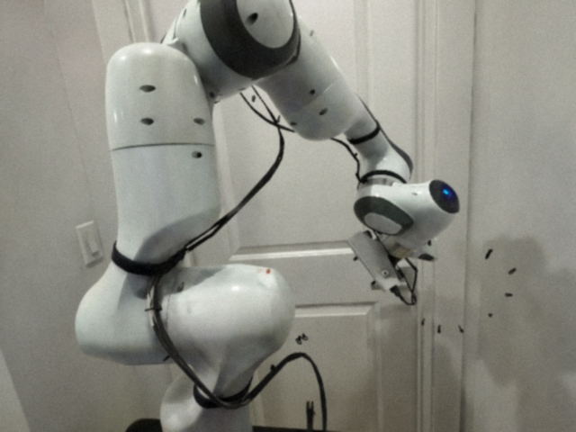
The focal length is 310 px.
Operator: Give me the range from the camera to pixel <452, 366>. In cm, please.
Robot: 95.7 centimeters
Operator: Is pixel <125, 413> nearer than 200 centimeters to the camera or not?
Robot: Yes
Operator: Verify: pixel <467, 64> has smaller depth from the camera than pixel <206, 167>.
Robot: No
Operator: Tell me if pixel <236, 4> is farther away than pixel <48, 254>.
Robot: No
